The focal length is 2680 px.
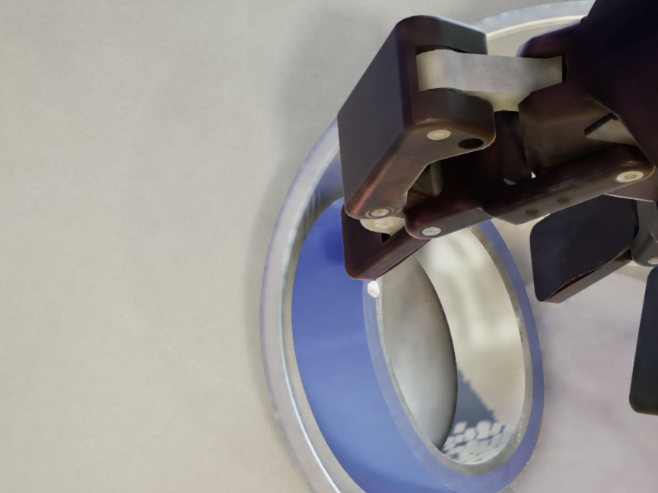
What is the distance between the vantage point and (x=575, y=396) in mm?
828

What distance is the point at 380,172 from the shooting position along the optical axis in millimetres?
611

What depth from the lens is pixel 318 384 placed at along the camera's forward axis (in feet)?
2.467

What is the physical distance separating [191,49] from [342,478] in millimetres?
173

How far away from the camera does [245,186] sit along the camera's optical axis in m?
0.858

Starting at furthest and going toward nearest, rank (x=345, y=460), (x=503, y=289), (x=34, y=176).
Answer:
1. (x=34, y=176)
2. (x=503, y=289)
3. (x=345, y=460)

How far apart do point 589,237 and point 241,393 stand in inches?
6.96

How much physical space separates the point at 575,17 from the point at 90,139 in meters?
0.170

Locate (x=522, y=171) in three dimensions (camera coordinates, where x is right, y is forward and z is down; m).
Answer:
(0.046, 0.637, -0.018)

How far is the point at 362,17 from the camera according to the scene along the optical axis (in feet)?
2.881

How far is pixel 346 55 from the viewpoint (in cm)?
87.3

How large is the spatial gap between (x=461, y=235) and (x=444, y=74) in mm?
214

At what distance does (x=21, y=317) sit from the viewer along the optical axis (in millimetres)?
845

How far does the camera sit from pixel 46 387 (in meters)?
0.837

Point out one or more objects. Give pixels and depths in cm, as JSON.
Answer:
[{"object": "blue tape roll", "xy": [468, 262], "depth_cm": 81.1}]

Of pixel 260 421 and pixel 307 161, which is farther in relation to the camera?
pixel 260 421

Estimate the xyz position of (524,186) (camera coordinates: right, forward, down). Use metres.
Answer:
(0.046, 0.625, -0.014)

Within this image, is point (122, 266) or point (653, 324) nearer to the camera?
point (653, 324)
